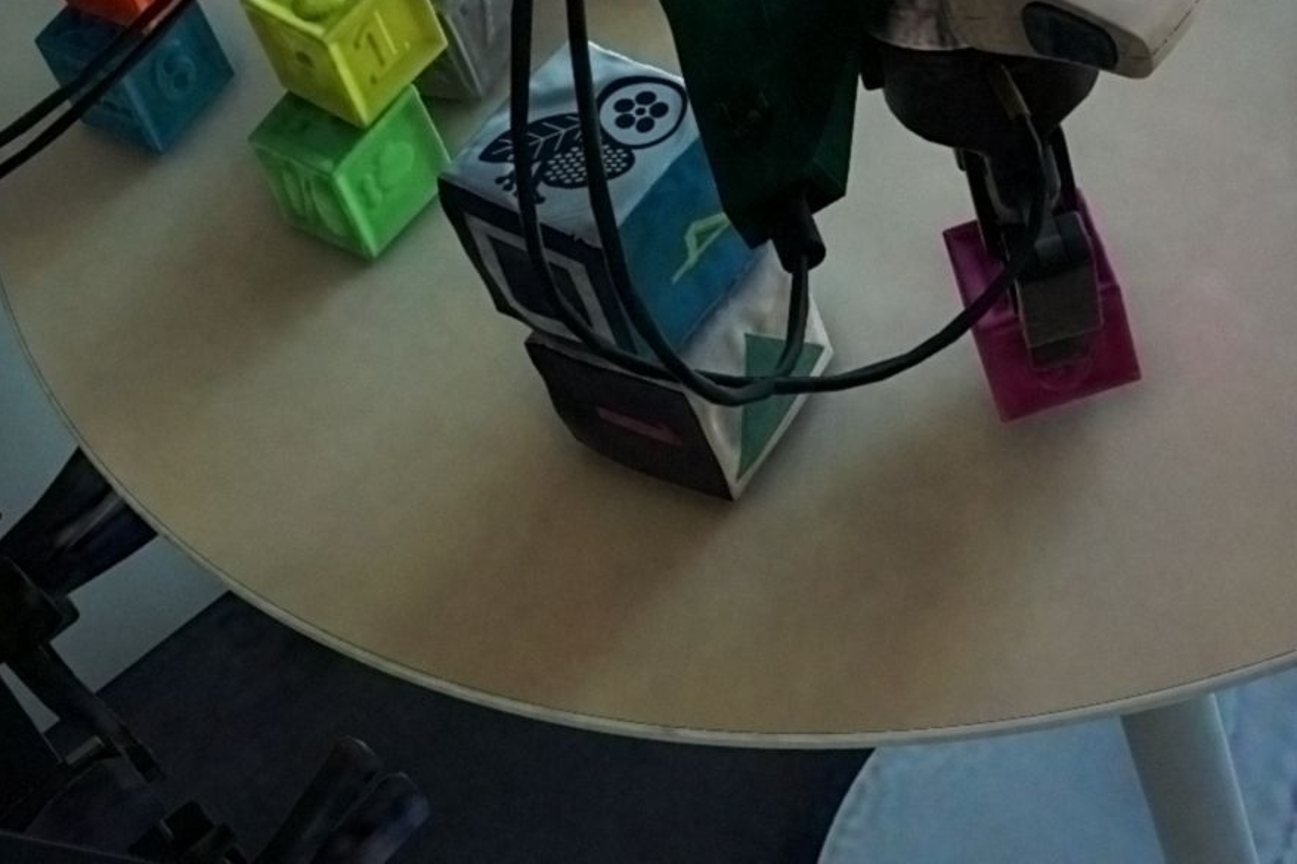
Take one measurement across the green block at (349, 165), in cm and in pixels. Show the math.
Real size ≈ 7.7 cm
Endpoints: (278, 200), (434, 126)
Apparent size = √((434 - 278)² + (200 - 126)²) = 173 px
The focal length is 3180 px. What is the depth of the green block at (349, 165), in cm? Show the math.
Distance from the camera = focal length · real size / apparent size = 3180 · 7.7 / 173 = 141.5 cm
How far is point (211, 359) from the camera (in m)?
1.34
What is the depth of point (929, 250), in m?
1.27
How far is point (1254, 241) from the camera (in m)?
1.23
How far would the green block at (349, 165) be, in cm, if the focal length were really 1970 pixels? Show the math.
Distance from the camera = focal length · real size / apparent size = 1970 · 7.7 / 173 = 87.7 cm
